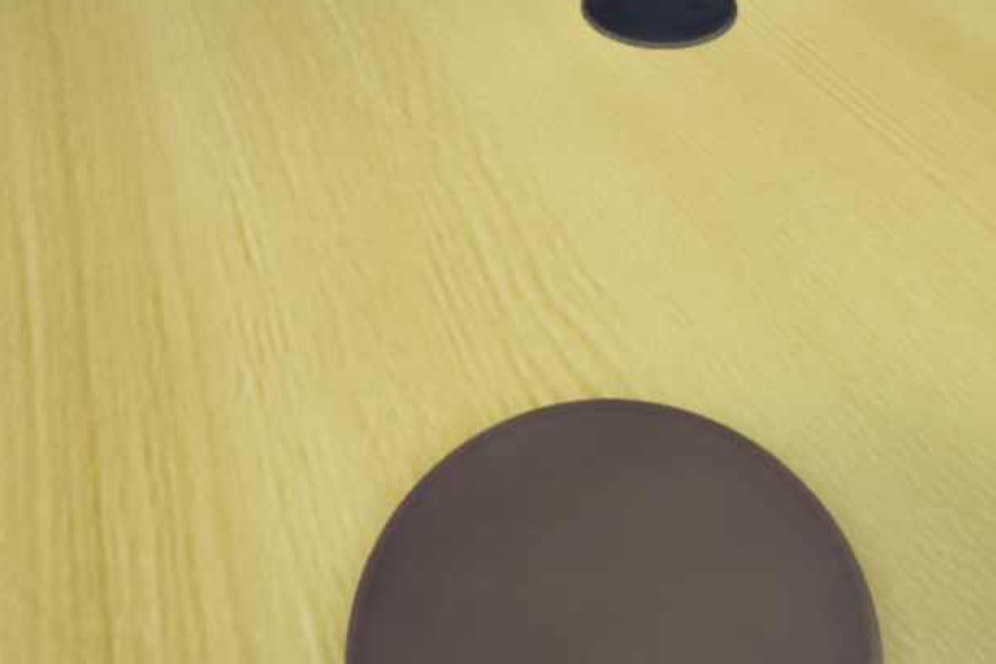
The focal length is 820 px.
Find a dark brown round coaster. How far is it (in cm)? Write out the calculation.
Pixel: (640, 601)
Opposite edges: (345, 661), (883, 661)
Span in pixels = 883 - 345 = 538 px
Actual span ≈ 9.9 cm
Distance = focal length × actual span / span in pixels = 820 × 9.9 / 538 = 15.1 cm
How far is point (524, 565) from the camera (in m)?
0.163
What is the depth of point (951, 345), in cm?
20.6
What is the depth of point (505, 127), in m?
0.264
